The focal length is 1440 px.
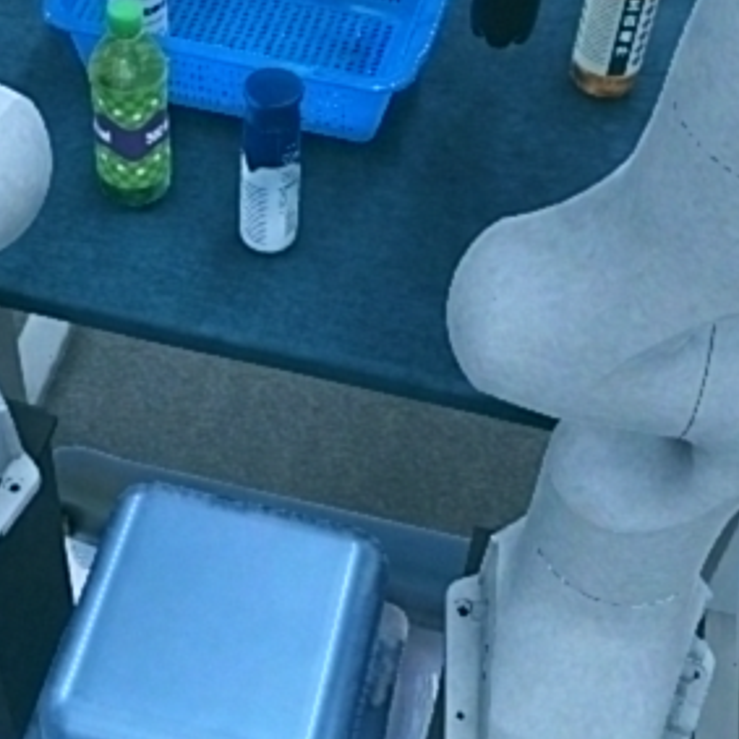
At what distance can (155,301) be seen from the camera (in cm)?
119.8

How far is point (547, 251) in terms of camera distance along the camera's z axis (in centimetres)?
72.4

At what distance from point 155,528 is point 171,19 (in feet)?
2.014

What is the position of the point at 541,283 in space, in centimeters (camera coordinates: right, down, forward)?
(8.5, -4.3, 72.2)

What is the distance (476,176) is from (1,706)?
2.057ft

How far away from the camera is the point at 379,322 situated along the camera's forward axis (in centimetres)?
120.3

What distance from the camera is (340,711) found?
0.968 metres

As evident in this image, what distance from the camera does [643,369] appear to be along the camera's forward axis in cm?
72.0

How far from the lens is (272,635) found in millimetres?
989

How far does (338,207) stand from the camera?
128.1cm

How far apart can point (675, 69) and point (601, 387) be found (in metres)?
0.187

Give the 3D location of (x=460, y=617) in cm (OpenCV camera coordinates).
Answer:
(6.3, 17.3, 103.5)

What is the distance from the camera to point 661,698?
0.931m
